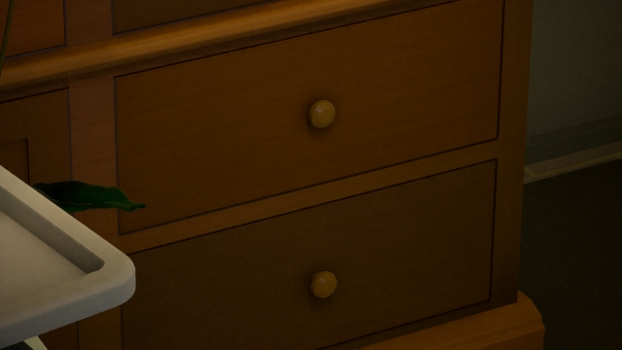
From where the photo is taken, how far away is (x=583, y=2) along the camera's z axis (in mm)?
3864

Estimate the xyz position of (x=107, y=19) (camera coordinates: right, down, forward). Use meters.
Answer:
(-0.235, -0.179, 2.900)

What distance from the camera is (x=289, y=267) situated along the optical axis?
318.7 centimetres

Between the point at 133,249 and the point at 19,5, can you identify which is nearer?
the point at 19,5

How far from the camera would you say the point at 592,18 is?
3887 millimetres

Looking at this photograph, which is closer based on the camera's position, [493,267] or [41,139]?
[41,139]

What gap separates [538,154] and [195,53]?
3.500 feet

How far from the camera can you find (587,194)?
3828 millimetres

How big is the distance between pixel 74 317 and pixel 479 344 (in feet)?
5.620

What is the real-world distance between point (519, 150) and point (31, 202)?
157.1cm

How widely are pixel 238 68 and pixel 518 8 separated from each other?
0.405 metres

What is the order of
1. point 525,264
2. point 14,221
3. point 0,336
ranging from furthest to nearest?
point 525,264 > point 14,221 > point 0,336

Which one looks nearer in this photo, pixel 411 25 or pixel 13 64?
pixel 13 64

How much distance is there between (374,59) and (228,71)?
0.207m

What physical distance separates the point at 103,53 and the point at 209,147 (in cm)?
22.3

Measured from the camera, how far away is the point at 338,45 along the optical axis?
3.083 meters

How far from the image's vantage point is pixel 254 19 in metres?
2.976

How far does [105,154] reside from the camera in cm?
297.4

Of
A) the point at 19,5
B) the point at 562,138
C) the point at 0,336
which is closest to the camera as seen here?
the point at 0,336

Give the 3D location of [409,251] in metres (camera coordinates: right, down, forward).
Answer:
(0.129, 0.100, 3.279)

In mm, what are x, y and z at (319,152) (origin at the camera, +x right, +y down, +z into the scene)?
(10, -29, 3136)

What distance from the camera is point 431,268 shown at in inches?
130.32

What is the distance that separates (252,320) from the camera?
3.192m
